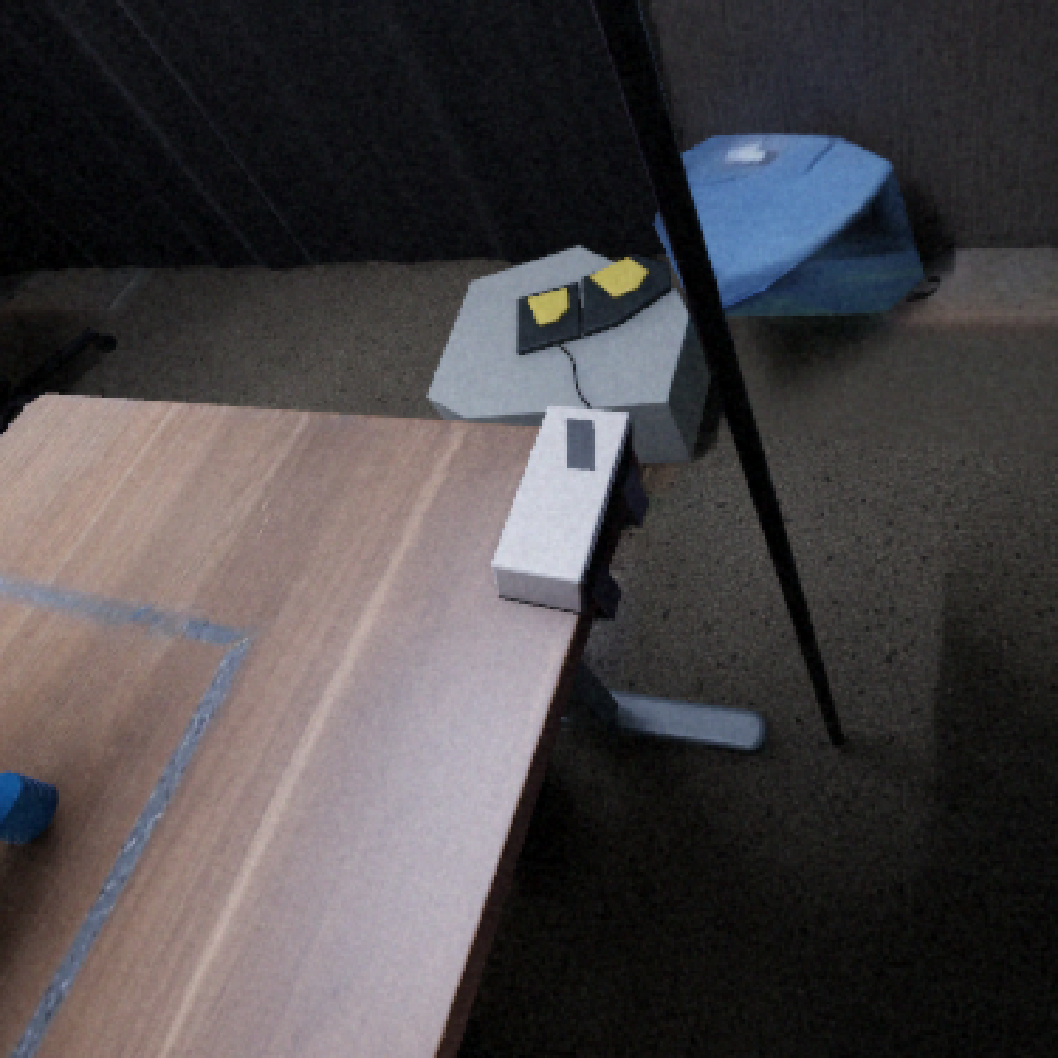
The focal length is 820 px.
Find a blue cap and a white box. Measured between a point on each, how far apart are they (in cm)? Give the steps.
Blue cap: at (1, 805), depth ~ 56.4 cm
White box: at (582, 495), depth ~ 57.4 cm
Difference across the image ~ 45.2 cm
Depth difference = 57.4 - 56.4 = 1.0 cm
Straight-line distance = sqrt(difference across the image**2 + depth difference**2) = sqrt(45.2**2 + 1.0**2) = 45.2 cm
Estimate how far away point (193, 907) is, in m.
0.519
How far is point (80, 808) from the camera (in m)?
0.585
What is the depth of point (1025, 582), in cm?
135.2
